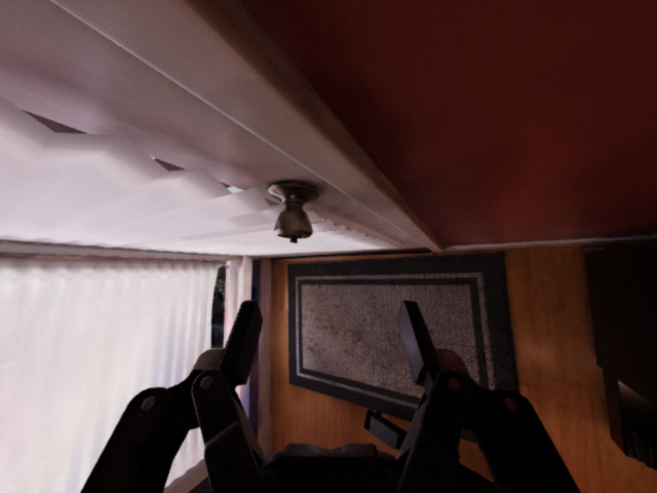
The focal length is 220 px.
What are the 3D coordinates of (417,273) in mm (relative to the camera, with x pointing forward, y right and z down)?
(1018, 415, 127)

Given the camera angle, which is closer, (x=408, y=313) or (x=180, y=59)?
(x=180, y=59)

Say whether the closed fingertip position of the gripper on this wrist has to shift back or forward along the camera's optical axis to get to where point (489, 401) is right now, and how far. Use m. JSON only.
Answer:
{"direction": "back", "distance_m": 0.054}

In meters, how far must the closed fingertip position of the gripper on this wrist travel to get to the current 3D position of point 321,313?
1.188

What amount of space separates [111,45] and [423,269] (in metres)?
1.073

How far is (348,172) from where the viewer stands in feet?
0.589

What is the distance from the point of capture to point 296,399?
1.317 metres

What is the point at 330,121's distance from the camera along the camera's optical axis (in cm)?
13.4

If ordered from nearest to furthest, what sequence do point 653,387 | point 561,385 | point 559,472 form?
point 559,472 → point 653,387 → point 561,385

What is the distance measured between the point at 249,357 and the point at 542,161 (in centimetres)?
28.9

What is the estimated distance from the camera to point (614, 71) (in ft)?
0.360

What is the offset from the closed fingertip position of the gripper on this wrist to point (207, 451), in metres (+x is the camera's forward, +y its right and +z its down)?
(-0.070, -0.038, 0.033)

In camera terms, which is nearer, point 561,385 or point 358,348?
point 561,385

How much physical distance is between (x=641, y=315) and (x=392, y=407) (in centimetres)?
89.7

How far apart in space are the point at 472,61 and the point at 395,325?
42.68 inches

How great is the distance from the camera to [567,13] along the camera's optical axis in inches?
3.34

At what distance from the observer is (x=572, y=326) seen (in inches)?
29.63

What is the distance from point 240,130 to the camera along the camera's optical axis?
0.158 m

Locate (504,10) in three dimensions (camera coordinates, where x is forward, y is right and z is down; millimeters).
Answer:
(84, 68, -91)

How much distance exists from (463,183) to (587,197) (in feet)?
0.706

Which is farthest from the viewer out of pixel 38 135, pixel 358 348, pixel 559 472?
pixel 358 348

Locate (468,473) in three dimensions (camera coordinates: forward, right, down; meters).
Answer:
(0.748, 0.482, 0.781)

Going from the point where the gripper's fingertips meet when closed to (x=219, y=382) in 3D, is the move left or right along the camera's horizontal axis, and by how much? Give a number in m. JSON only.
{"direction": "left", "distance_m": 0.043}

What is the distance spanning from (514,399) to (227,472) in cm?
10.0

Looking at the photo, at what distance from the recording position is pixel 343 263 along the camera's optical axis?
1223 mm

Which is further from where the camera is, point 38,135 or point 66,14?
point 38,135

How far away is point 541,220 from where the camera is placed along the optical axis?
448mm
